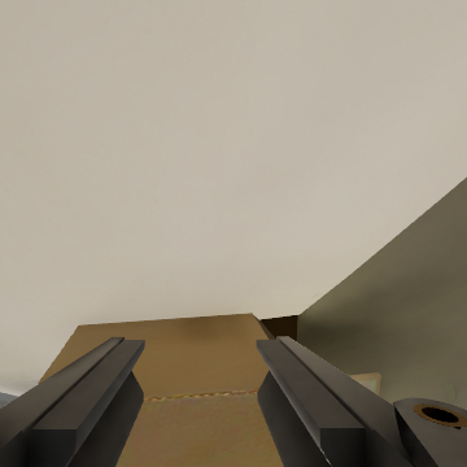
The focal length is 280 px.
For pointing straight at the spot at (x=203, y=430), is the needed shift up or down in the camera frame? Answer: down
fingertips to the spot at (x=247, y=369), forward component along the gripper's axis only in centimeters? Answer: roughly 6.1 centimetres
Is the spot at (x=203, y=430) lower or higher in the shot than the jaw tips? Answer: lower
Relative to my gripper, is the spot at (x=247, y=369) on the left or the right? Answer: right
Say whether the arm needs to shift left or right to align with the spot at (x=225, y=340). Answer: right
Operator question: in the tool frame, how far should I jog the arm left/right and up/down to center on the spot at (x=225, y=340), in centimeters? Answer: 1.6 centimetres to the right, 1.4 centimetres down
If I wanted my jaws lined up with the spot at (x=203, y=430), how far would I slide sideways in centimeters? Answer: 0.1 centimetres to the right
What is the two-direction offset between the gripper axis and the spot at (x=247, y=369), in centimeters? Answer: 2.6 centimetres to the right, 2.1 centimetres down
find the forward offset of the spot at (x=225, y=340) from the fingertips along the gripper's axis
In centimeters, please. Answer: roughly 9.0 centimetres
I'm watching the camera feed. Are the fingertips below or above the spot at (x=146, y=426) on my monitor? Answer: above
